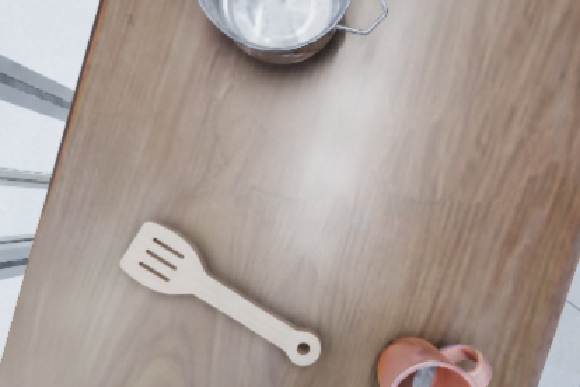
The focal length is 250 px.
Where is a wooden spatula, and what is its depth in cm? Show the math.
Pixel: (168, 268)
Opposite edges: (131, 242), (320, 340)
Size in the image = √((320 - 131)² + (340 - 242)²) = 213 px
True size ≈ 14.9 cm
Distance from the camera = focal length × true size / size in the image = 250 × 14.9 / 213 = 17.5 cm
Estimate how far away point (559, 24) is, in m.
0.184
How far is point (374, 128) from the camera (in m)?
0.182
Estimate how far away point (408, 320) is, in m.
0.188
